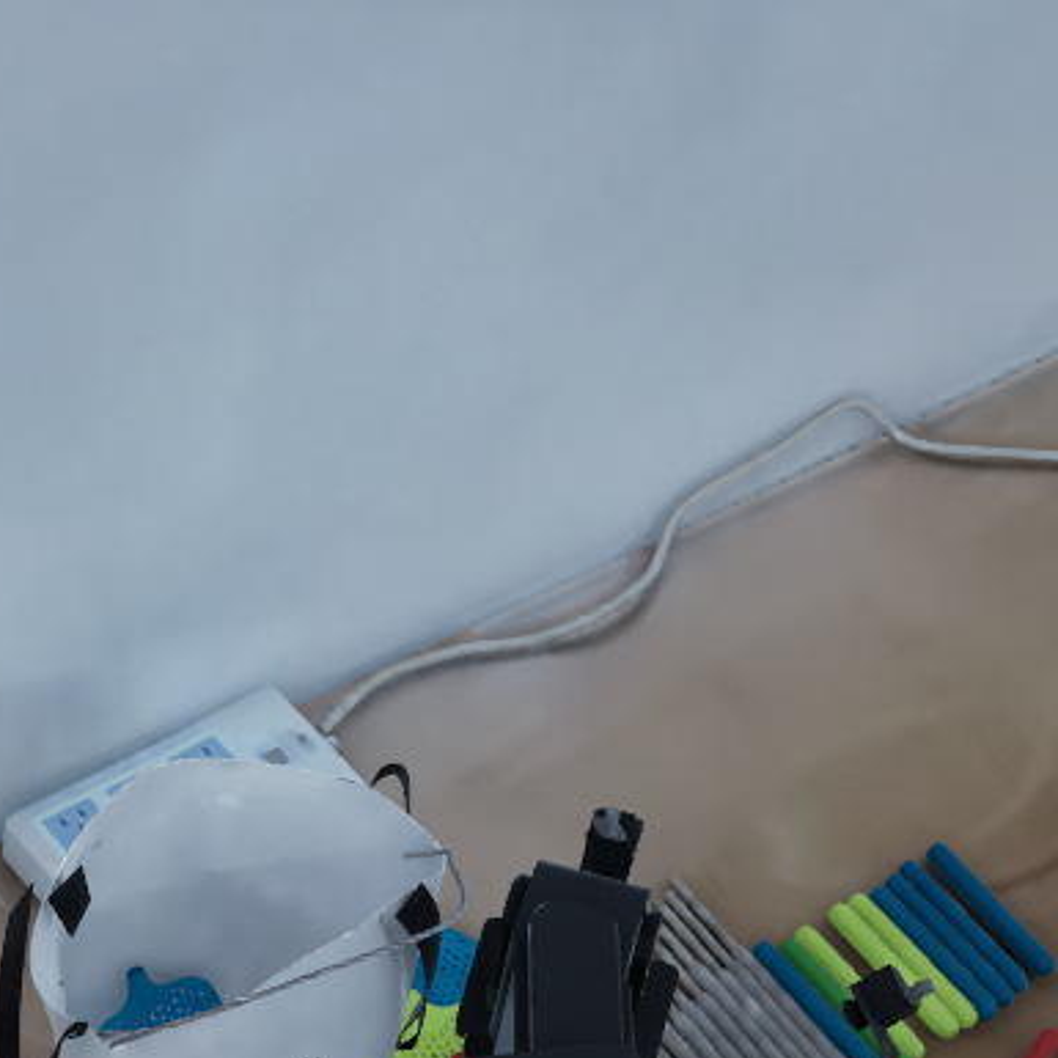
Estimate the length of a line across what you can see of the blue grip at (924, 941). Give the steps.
True size ≈ 10.3 cm
Edges: (875, 887), (994, 1017)
Size in pixels = √((994 − 875)² + (1017 − 887)²) = 176 px
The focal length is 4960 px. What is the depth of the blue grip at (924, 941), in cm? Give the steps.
Depth = focal length × true size ÷ size in pixels = 4960 × 10.3 ÷ 176 = 290.3 cm
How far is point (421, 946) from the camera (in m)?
2.42
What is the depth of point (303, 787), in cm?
248.4
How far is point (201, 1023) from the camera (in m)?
2.37
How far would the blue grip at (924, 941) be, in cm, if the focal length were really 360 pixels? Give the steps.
Depth = focal length × true size ÷ size in pixels = 360 × 10.3 ÷ 176 = 21.1 cm
